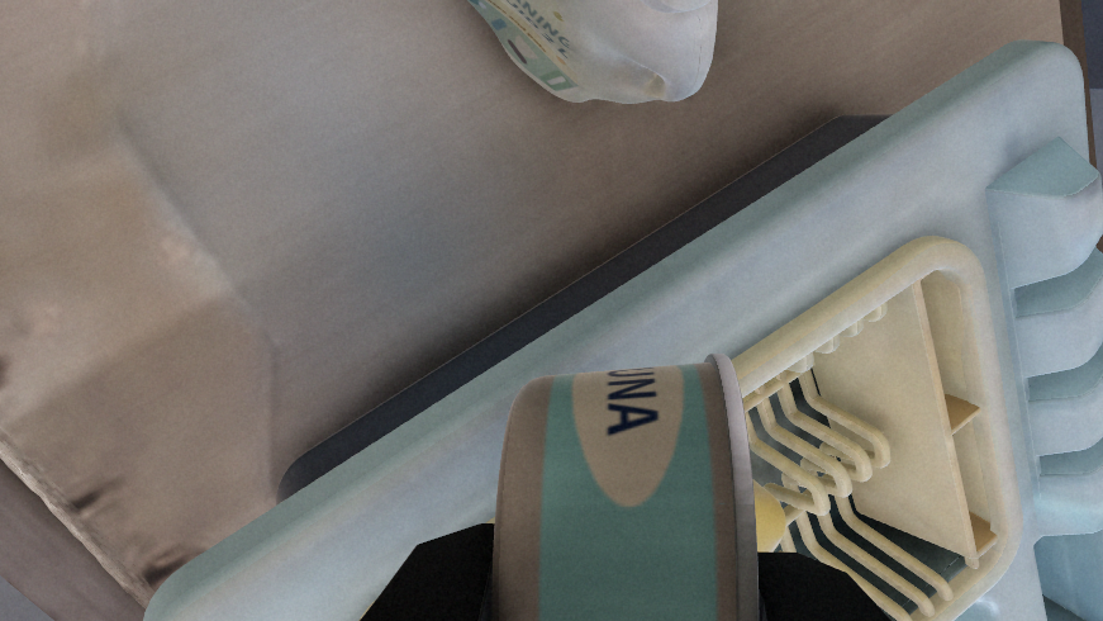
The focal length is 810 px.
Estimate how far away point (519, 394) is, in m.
0.119
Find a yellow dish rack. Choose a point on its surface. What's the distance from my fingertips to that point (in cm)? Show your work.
Where the fingertips would meet: at (624, 606), depth: about 11.8 cm
Yellow dish rack: at (888, 397), depth: about 23.6 cm
Ahead = object depth - fingertip depth = 23.6 - 11.8 = 11.8 cm
Right of the fingertips: about 7.8 cm
Down from the fingertips: about -2.6 cm
Total distance = sqrt(ahead^2 + right^2 + down^2) = sqrt(11.8^2 + 7.8^2 + (-2.6)^2) = 14.4 cm
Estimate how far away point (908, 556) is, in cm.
26.5
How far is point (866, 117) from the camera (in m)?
0.266
